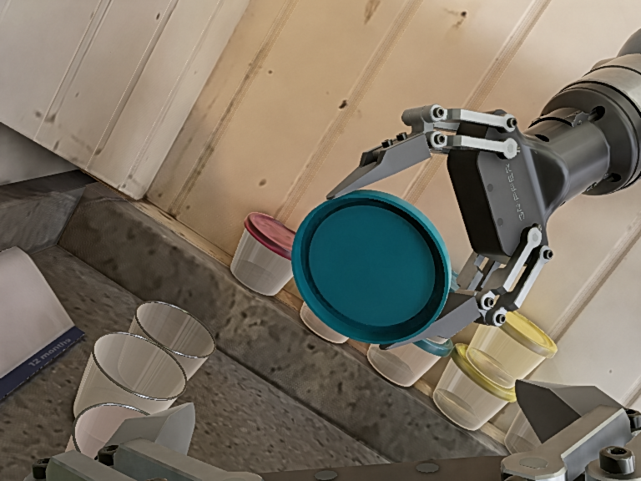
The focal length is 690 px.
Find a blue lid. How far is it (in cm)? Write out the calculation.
Pixel: (354, 242)
Endpoints: (313, 208), (430, 325)
Size in pixels = √((430 - 313)² + (325 - 208)²) = 165 px
Actual size ≈ 8.2 cm
Depth = focal length × actual size / size in pixels = 690 × 8.2 / 165 = 34.3 cm
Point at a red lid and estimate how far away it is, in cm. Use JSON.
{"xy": [276, 234], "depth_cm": 70.9}
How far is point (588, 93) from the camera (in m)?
0.405
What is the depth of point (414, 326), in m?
0.350
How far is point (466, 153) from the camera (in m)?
0.370
